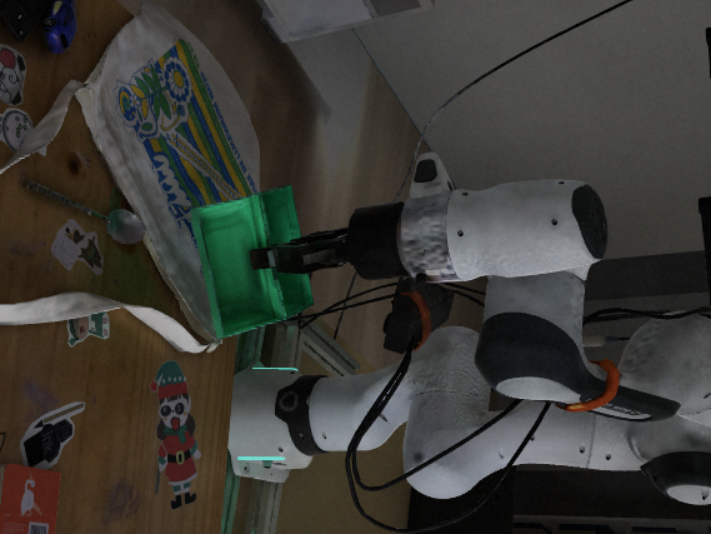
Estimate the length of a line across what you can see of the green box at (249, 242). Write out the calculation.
Real span ≈ 13.9 cm
Edges: (240, 197), (266, 324)
Span in pixels = sqrt((266 - 240)^2 + (324 - 197)^2) = 130 px
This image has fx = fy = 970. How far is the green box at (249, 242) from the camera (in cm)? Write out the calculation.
Depth = focal length * real span / span in pixels = 970 * 13.9 / 130 = 103.7 cm
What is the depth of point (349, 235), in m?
0.948
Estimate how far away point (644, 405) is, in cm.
98.6
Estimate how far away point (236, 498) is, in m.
1.490
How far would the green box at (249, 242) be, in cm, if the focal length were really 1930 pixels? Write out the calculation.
Depth = focal length * real span / span in pixels = 1930 * 13.9 / 130 = 206.4 cm
